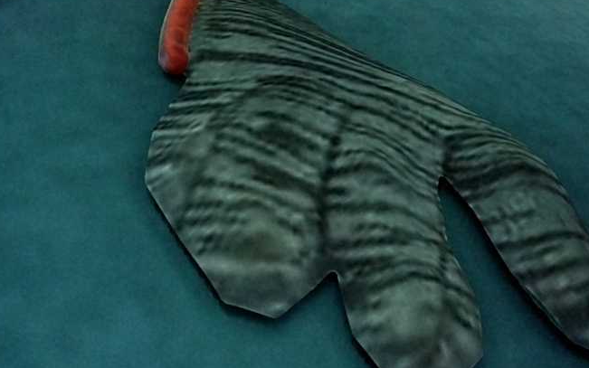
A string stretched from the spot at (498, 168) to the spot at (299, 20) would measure 3.4in.
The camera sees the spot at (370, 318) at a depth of 4.1in.
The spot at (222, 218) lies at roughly 4.4in from the camera.
